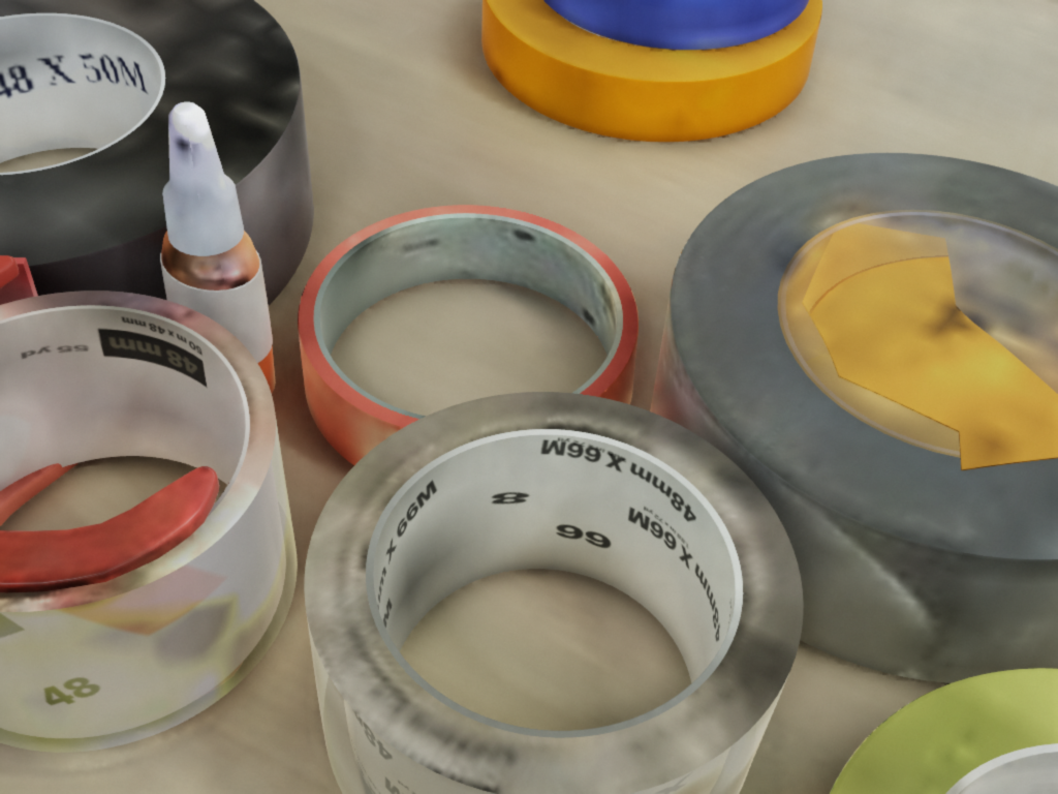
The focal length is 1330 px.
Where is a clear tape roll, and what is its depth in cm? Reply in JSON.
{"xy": [403, 496], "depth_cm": 27.2}
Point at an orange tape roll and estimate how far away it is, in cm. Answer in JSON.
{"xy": [739, 96], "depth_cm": 43.4}
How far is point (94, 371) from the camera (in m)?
0.314
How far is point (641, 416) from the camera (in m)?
0.290
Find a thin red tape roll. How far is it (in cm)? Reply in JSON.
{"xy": [418, 261], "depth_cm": 38.1}
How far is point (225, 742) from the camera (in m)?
0.286
